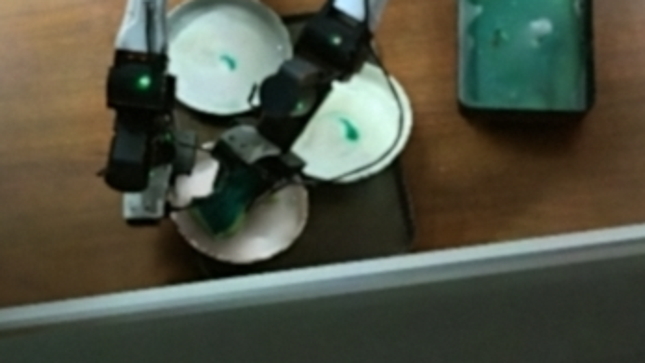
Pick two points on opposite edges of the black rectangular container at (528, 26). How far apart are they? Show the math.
Physical span ≈ 18.2 cm
Edge pixels: (455, 34), (592, 34)
Apparent span = 592 - 455 = 137 px
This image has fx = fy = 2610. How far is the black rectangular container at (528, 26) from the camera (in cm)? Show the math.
Depth = focal length × physical span / apparent span = 2610 × 18.2 / 137 = 346.7 cm
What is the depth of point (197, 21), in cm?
357.6
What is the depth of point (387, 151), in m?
3.33
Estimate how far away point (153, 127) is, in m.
3.25
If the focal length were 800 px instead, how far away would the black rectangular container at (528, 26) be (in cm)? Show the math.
Depth = focal length × physical span / apparent span = 800 × 18.2 / 137 = 106.3 cm
